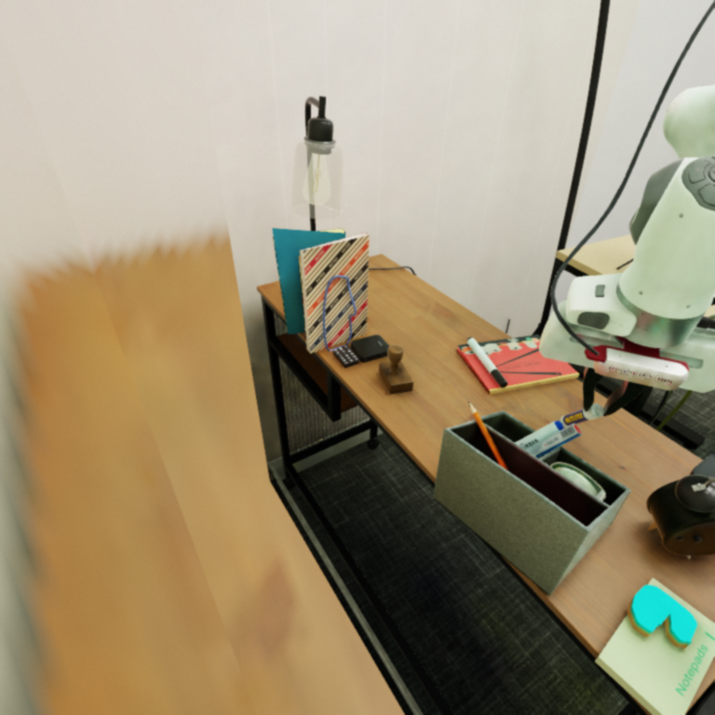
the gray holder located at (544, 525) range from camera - 481 mm
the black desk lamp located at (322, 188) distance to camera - 831 mm
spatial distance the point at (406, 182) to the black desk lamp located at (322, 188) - 461 mm
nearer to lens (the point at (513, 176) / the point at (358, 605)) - the point at (358, 605)
